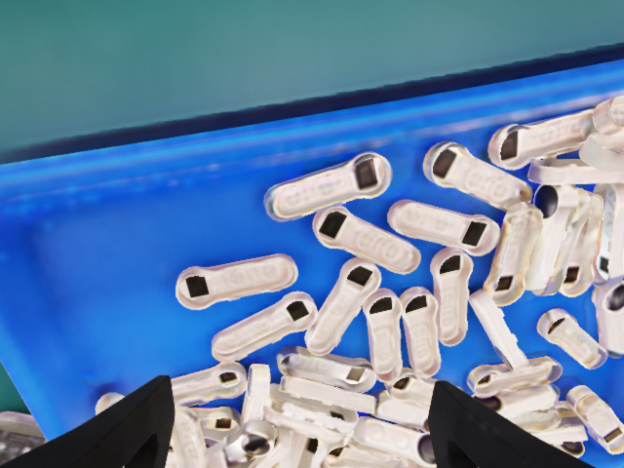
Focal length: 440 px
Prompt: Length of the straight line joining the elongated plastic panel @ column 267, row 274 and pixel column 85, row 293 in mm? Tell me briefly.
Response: About 82 mm.

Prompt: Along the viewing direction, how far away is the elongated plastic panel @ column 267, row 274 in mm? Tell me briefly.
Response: About 202 mm.

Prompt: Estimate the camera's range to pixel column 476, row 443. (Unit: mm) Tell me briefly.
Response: Approximately 85 mm.

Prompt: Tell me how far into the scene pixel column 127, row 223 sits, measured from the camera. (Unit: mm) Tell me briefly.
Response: Around 182 mm.

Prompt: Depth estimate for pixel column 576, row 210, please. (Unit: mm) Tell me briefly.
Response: 205 mm, roughly.

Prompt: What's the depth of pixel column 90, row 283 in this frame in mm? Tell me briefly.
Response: 187 mm or so.

